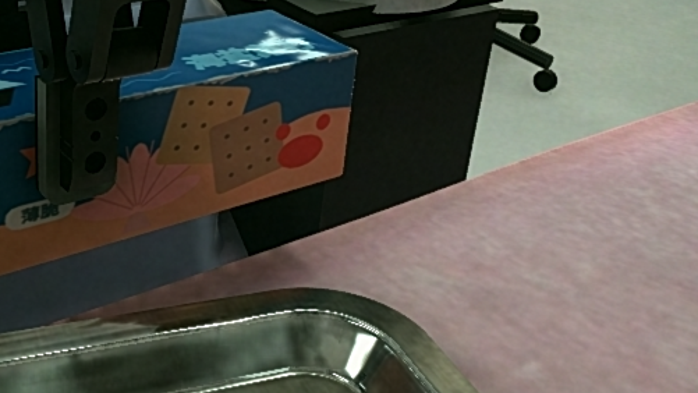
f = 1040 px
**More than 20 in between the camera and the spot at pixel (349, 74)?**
No.

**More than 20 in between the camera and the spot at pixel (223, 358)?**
No.

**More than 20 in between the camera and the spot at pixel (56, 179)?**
No.

